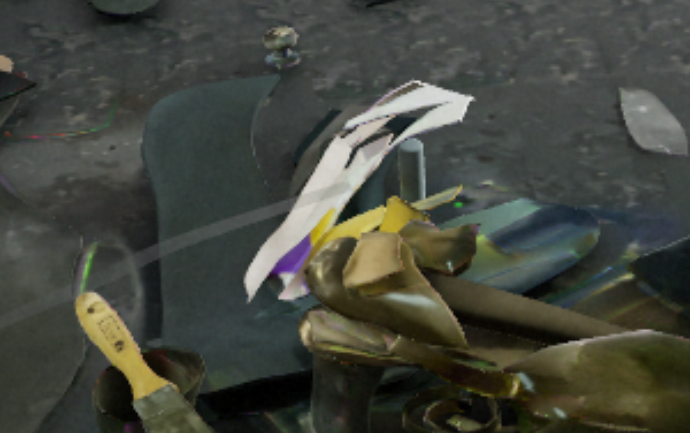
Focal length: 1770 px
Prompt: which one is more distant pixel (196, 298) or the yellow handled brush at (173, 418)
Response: pixel (196, 298)

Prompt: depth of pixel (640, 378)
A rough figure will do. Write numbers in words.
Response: ninety-six centimetres

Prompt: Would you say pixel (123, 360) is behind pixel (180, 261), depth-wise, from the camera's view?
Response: no

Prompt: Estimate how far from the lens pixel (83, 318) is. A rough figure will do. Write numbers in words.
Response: ninety-seven centimetres

